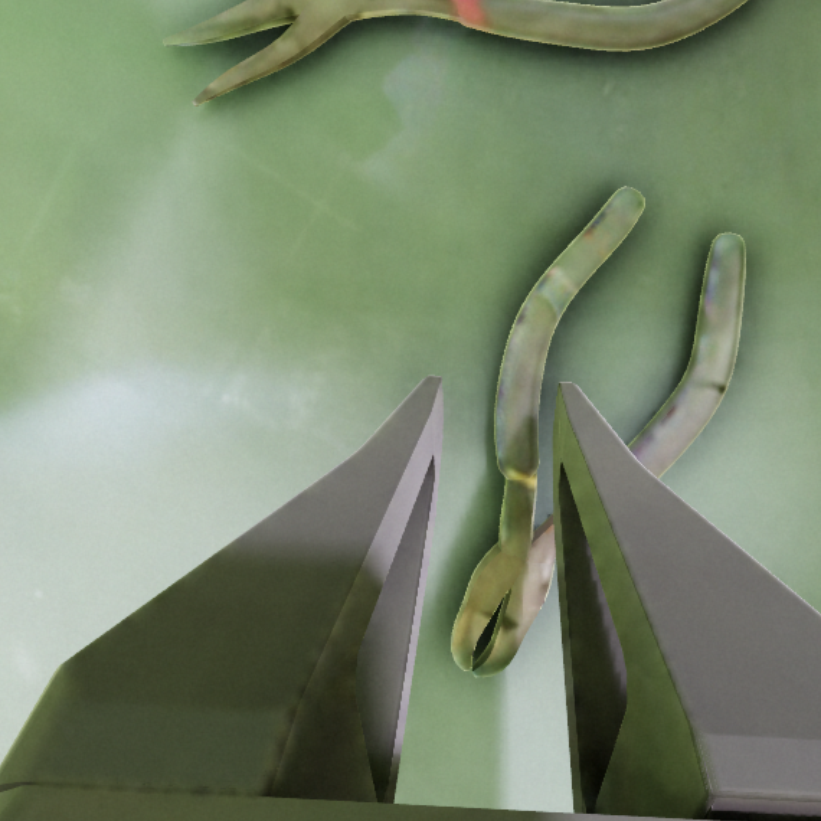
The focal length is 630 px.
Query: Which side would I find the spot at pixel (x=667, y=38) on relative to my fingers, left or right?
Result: right
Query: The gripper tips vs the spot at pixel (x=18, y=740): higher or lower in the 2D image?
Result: higher
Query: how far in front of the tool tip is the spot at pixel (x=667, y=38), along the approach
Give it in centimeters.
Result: 4 cm
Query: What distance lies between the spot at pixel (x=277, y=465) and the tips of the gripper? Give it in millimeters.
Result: 58 mm
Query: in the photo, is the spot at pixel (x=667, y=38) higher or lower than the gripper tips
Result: higher
